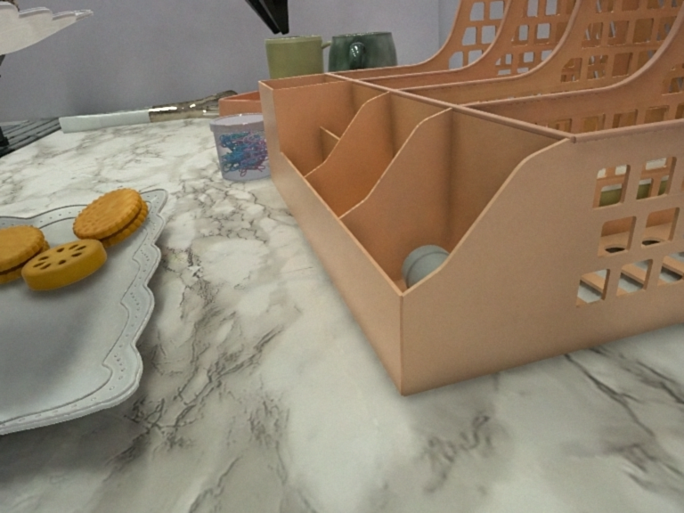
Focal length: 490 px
how far apart the orange divided storage rack at x=378, y=142 and the round sandwich cookie at x=115, y=210
Tell me briefly. -> ~17.5 cm
How far is the spot at x=416, y=302 from me, looking through this camera? Answer in a sentence. -> It's about 17.1 cm away.
How far is the yellow round cookie at x=86, y=254 located from the spot at x=93, y=451? Answer in a sentence. -> I'd say 14.6 cm.
Tell me how far into the scene the yellow round cookie at x=86, y=254 sits, measured from the camera. Answer in a sentence. -> It's roughly 28.6 cm from the lens.
When you look at this photo, can you tell me which of the two, the orange divided storage rack at x=378, y=142 or the spot at x=434, y=468, is positioned farther away from the camera that took it? Tell me briefly. -> Probably the orange divided storage rack at x=378, y=142.
